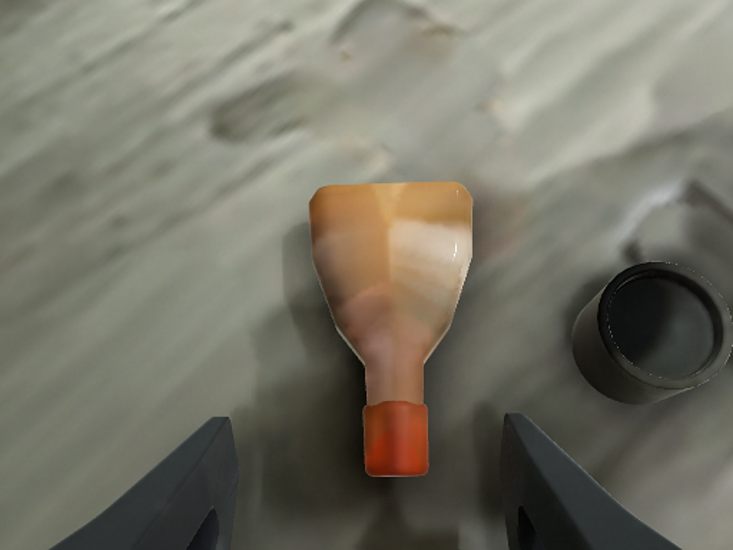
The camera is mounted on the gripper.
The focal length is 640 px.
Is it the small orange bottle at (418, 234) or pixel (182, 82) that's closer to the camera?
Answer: small orange bottle at (418, 234)
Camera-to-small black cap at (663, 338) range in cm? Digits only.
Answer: 11.9
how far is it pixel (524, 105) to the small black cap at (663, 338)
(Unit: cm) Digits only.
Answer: 6.6
